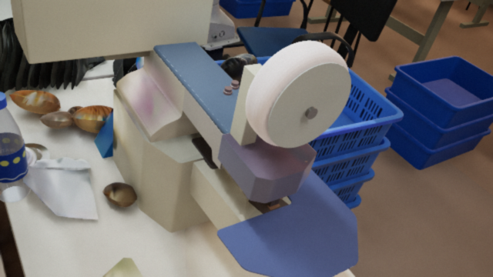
will need to grip the white crumpled tissue, how wide is it
(Unit: millimeters) -> Roughly 111 mm
How far back from the lens is the white crumpled tissue in millimeters? -> Roughly 848 mm
